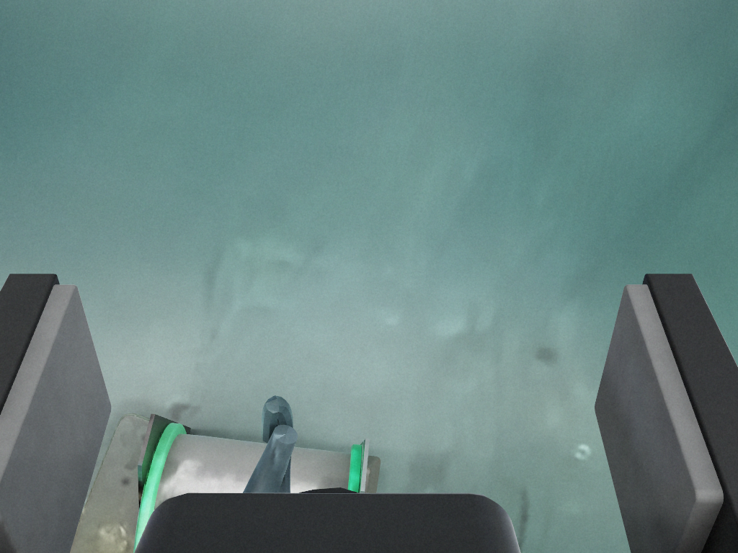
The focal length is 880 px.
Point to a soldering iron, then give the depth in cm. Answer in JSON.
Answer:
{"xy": [267, 473], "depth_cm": 25.4}

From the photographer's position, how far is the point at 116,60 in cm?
46.8

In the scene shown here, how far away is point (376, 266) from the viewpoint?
456 mm

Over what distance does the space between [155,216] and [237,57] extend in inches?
3.78

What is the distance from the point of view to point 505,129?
1.543ft

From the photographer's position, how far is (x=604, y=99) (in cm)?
47.5

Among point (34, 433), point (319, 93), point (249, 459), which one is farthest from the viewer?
point (319, 93)

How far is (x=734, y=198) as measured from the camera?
469mm

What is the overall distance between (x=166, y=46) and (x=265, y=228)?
0.113 m

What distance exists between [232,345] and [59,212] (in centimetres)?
11.3

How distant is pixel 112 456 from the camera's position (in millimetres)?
429

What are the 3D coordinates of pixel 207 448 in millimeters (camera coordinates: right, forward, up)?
(-66, 359, -70)

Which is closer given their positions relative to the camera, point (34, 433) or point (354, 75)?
point (34, 433)

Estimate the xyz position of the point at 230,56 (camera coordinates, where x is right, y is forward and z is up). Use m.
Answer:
(-0.074, 0.471, 0.118)

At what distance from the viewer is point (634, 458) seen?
0.119 metres

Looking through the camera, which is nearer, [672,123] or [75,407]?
[75,407]

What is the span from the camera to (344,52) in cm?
47.4

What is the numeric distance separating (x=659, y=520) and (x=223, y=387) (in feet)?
1.153
